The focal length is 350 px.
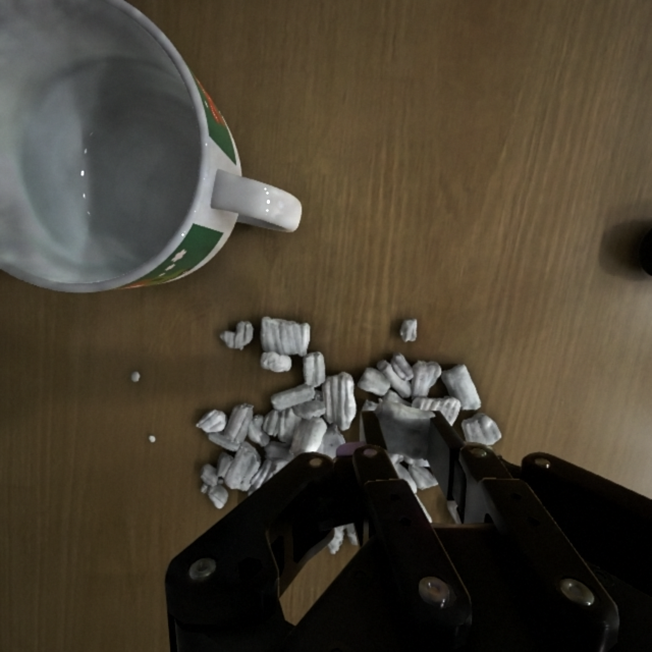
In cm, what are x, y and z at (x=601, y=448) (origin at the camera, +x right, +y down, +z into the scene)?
(19.4, 8.6, 24.9)

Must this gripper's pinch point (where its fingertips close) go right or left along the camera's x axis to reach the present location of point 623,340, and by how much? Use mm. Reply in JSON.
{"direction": "right", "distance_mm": 165}

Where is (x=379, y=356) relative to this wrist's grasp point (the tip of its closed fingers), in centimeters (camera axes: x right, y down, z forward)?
(0.3, -2.8, 7.7)

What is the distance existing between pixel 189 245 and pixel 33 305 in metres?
0.17

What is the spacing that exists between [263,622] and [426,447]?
0.10m

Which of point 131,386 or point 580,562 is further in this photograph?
point 131,386

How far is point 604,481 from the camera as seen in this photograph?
0.339ft

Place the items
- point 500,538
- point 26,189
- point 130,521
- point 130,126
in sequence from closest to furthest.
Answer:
1. point 500,538
2. point 26,189
3. point 130,126
4. point 130,521

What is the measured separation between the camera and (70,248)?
0.659 ft

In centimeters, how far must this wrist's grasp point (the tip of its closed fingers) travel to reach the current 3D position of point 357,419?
8.7

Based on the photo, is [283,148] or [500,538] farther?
[283,148]

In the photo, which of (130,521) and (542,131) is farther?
(130,521)

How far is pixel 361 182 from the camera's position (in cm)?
22.7

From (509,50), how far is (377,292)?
164 millimetres

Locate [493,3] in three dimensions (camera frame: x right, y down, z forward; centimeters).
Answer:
(9.9, -19.0, 20.9)

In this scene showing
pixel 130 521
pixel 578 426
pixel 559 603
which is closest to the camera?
pixel 559 603

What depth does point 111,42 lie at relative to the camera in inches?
6.50

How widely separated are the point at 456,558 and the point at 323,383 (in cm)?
16.4

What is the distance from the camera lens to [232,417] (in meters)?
0.25

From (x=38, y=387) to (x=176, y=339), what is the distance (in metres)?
0.11

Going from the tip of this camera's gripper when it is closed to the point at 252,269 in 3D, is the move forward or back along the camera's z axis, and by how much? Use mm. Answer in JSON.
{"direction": "forward", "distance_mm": 71}

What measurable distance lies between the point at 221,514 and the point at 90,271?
0.636 feet

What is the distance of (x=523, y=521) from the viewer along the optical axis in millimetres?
82

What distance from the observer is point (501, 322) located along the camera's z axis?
23.8 centimetres

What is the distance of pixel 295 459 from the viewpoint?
117mm

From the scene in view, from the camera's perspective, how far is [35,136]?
0.623 ft

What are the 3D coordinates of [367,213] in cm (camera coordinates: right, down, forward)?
(2.7, -7.3, 23.0)
